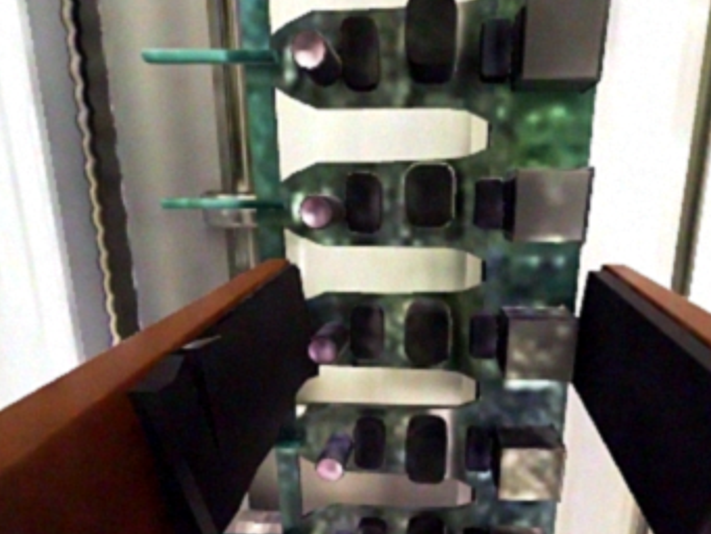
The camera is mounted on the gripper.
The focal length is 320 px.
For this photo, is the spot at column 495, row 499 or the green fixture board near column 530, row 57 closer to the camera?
the green fixture board near column 530, row 57
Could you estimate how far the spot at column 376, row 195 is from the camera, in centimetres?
6.6 cm
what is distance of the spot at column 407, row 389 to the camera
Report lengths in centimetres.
24.6 cm
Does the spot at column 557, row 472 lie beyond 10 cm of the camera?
no
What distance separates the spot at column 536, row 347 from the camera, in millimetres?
56 mm
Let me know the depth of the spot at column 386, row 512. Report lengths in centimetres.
8.1 cm
